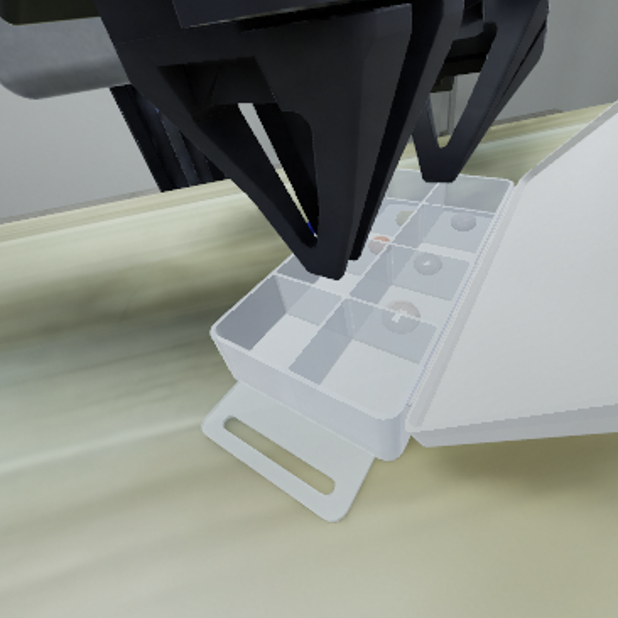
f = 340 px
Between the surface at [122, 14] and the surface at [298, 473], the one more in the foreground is the surface at [122, 14].
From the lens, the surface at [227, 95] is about 79 millimeters away.
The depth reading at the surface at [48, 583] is 90 millimeters.
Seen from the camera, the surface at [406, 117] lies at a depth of 81 millimeters.
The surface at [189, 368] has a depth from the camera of 129 millimeters.
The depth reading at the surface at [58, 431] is 121 millimeters.
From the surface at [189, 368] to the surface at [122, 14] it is 102 millimeters.
